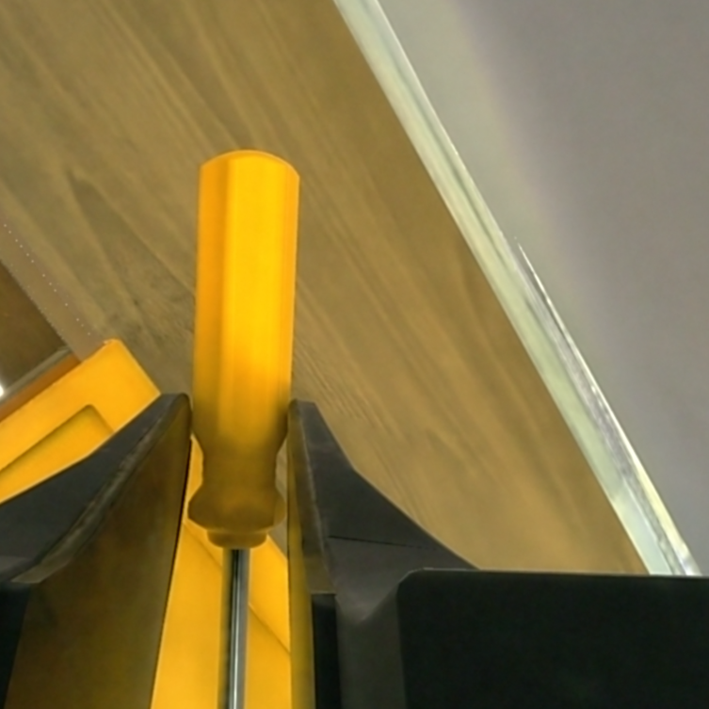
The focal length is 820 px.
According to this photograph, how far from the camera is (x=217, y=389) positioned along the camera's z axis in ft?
0.453

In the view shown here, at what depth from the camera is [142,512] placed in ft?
0.346

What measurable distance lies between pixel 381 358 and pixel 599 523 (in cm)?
15.7

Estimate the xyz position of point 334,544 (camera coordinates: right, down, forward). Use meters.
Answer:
(-0.002, 0.019, 0.082)

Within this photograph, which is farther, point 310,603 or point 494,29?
point 494,29

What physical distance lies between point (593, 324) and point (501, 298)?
0.048 metres

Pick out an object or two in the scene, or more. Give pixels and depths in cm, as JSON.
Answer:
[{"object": "yellow screwdriver", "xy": [230, 421], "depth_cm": 13.7}]

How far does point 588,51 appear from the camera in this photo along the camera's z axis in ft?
1.074

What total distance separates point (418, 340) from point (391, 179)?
0.077 meters

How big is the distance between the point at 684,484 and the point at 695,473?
0.015 metres

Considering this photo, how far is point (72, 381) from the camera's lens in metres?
0.185

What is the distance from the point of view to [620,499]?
1.514 ft

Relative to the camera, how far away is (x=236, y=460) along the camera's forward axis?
0.457 feet

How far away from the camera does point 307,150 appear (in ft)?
1.220

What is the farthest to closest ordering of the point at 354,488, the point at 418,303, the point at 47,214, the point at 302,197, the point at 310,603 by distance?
the point at 418,303
the point at 302,197
the point at 47,214
the point at 354,488
the point at 310,603

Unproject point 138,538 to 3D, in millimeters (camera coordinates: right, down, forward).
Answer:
(-28, 24, 104)

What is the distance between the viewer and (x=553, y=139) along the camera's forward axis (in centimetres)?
37.0

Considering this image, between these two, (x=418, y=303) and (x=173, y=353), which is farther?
(x=418, y=303)
